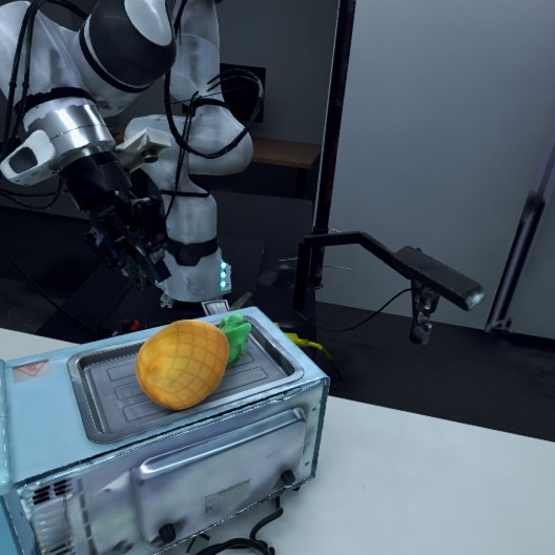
Q: The surface at (389, 120) or the light blue appliance near (248, 449), farther from camera?
A: the surface at (389, 120)
Q: The surface at (371, 175) or the surface at (254, 427), farther from camera?
A: the surface at (371, 175)
Q: The plush pineapple near (164, 362) or the surface at (102, 138), farther from camera?
A: the surface at (102, 138)
Q: The surface at (94, 181) or the surface at (57, 478), farther from camera?
A: the surface at (94, 181)
Q: Please give distance of the surface at (371, 175) from the surface at (254, 427). Give it in centimeters. No need to be exact. Don't use digits.
A: two hundred one centimetres
Q: Looking at this photo, what's the depth of the surface at (347, 476) in centimeters? No need to be exact. Don't use digits.
A: sixty-one centimetres
